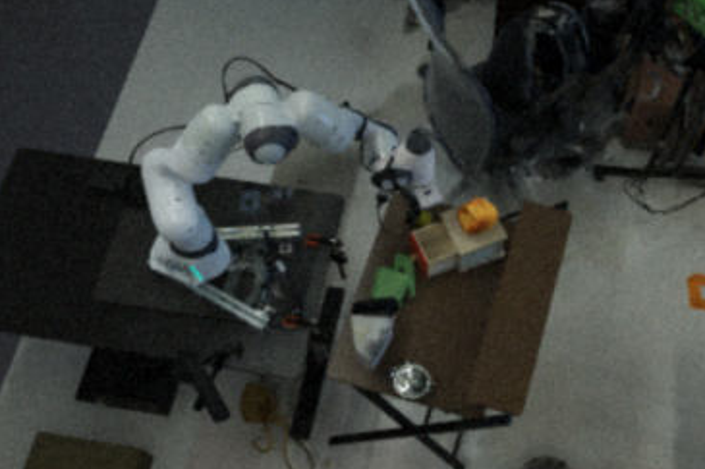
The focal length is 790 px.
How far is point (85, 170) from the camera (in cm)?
242.8
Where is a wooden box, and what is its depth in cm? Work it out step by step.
Position in the image: (462, 253)
Edges: (446, 211), (467, 270)
Size in the image = √((467 - 446)² + (270 - 211)²) = 63 px
Actual size ≈ 18.3 cm
Depth = focal length · actual size / size in the image = 790 · 18.3 / 63 = 229.5 cm
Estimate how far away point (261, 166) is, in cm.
329.7
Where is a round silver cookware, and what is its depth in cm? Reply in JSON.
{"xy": [408, 377], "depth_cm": 214.6}
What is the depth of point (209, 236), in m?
2.104
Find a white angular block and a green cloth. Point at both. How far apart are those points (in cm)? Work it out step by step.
White angular block: pixel (367, 332), depth ≈ 209.5 cm
Green cloth: pixel (400, 288), depth ≈ 226.8 cm
Difference in the image plane ≈ 14.7 cm
Depth difference = 226.8 - 209.5 = 17.3 cm
Distance = √(difference in the image plane² + depth difference²) = √(14.7² + 17.3²) = 22.7 cm
